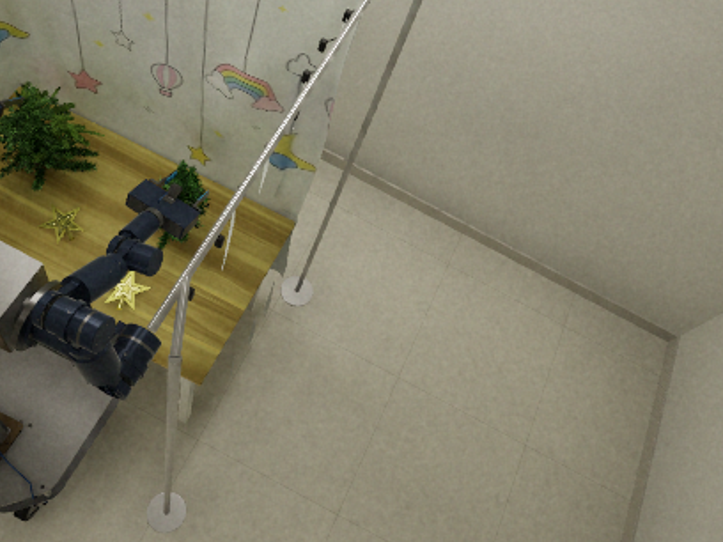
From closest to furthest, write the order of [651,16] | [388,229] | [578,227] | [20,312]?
[20,312] < [651,16] < [578,227] < [388,229]

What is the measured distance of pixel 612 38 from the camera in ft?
7.626

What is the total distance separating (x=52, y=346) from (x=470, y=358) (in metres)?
1.992

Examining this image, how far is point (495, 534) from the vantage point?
9.902 ft

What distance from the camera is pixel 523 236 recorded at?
3.377 m

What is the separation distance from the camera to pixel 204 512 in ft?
9.189

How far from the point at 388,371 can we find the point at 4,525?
4.972 ft

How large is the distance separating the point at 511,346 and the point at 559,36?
57.40 inches

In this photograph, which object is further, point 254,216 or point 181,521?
point 181,521

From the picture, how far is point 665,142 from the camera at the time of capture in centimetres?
258.6

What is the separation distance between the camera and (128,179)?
8.014 feet

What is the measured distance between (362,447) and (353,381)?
264mm

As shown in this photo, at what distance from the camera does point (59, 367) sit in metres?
2.490

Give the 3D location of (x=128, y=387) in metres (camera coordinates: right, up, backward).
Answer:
(-0.517, -0.256, -1.685)

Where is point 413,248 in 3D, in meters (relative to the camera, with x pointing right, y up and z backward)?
(0.240, 0.104, -3.447)

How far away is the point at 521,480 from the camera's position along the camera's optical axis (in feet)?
10.266

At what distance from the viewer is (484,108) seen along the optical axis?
110.89 inches

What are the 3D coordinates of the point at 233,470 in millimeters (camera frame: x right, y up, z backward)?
(-483, -746, -2882)

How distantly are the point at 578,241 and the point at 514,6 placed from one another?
121.5 centimetres

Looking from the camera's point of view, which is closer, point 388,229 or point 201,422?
point 201,422

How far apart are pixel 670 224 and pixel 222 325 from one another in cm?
176.5

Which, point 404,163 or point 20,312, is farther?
point 404,163

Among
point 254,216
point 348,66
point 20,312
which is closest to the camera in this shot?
point 20,312
